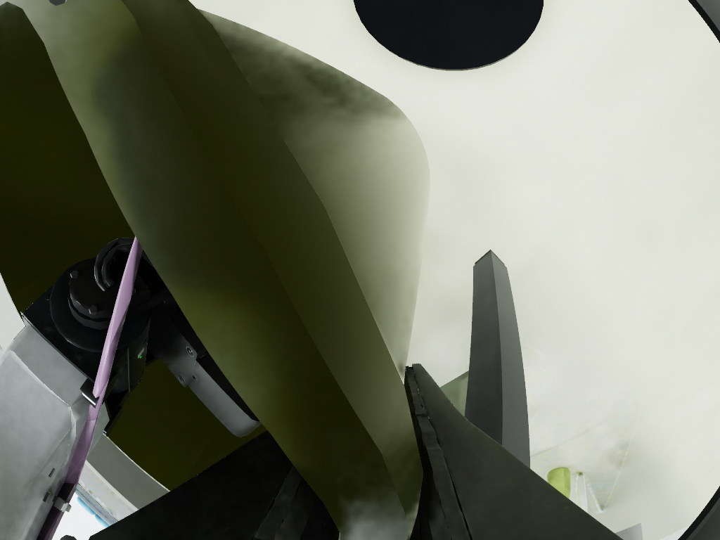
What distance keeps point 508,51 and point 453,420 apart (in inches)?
26.47

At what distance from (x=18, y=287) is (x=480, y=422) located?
17.62 inches

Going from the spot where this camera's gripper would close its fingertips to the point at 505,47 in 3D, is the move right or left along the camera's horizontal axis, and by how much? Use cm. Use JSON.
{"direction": "right", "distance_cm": 27.7}

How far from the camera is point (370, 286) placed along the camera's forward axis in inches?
2.45

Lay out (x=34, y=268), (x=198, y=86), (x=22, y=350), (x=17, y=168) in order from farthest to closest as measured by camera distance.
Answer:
(x=34, y=268) → (x=17, y=168) → (x=22, y=350) → (x=198, y=86)

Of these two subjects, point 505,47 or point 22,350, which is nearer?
point 22,350

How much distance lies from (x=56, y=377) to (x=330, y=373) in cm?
14.6

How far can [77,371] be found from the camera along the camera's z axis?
96 mm

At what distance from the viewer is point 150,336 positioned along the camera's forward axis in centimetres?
17.2

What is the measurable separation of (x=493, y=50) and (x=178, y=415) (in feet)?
2.393

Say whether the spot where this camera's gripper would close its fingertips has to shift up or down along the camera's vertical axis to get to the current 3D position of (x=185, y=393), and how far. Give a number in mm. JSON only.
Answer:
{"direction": "down", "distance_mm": 69}

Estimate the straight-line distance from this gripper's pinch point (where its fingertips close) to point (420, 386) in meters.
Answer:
0.023

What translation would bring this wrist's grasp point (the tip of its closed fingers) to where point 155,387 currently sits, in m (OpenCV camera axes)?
(-0.176, 0.064, 0.123)

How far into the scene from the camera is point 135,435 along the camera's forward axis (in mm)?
183

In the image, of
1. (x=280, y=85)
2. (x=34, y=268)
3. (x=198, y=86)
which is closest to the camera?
(x=198, y=86)

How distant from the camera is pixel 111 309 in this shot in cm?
11.1

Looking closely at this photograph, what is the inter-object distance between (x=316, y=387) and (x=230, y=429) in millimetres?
178

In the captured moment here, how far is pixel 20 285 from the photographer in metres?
0.141

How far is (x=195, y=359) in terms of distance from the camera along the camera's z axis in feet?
0.496

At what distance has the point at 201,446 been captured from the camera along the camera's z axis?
0.194 m

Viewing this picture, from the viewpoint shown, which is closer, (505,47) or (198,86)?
(198,86)

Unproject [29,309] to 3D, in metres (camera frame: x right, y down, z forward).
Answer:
(-0.155, 0.018, 0.091)

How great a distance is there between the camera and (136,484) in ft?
1.660

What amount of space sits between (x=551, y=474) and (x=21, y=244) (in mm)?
1501

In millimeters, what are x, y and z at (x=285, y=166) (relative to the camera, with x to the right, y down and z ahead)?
(-7, -9, 27)

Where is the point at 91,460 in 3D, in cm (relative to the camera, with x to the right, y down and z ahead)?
(-62.9, 44.7, 46.4)
